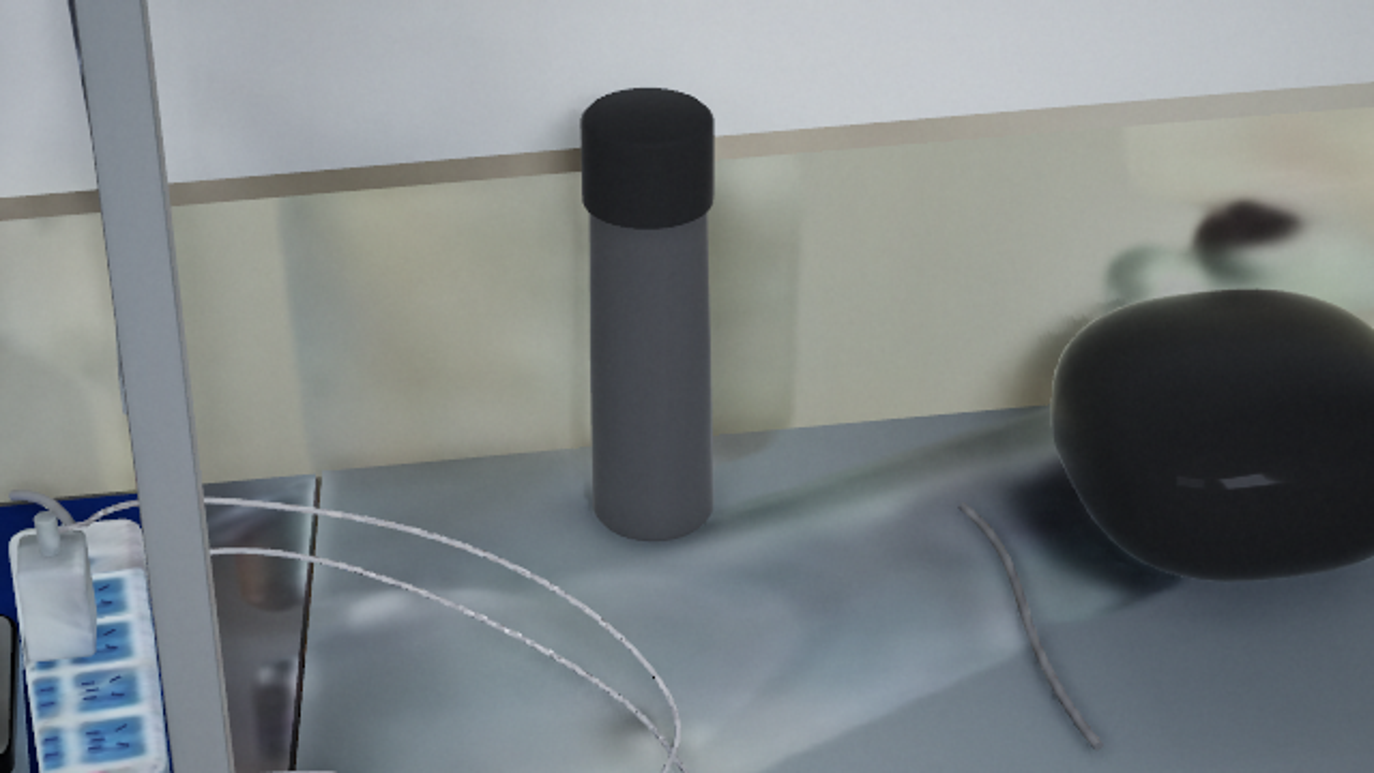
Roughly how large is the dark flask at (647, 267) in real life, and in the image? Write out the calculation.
Physical span ≈ 27.8 cm
Endpoints: (647, 88), (647, 540)
Apparent span = 540 − 88 = 452 px
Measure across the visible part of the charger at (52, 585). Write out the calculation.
Physical span ≈ 3.9 cm
Endpoints: (17, 591), (92, 580)
Apparent span = √((92 − 17)² + (591 − 580)²) = 76 px
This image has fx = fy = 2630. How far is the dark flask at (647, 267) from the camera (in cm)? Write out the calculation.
Depth = focal length × physical span / apparent span = 2630 × 27.8 / 452 = 161.8 cm
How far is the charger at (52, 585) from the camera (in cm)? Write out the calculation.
Depth = focal length × physical span / apparent span = 2630 × 3.9 / 76 = 135.0 cm
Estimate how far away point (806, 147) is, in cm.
160.4
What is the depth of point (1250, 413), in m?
1.501
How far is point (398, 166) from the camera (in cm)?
156.3
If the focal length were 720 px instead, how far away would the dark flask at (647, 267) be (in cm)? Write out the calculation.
Depth = focal length × physical span / apparent span = 720 × 27.8 / 452 = 44.3 cm
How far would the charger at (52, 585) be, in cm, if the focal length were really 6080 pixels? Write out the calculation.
Depth = focal length × physical span / apparent span = 6080 × 3.9 / 76 = 312.0 cm
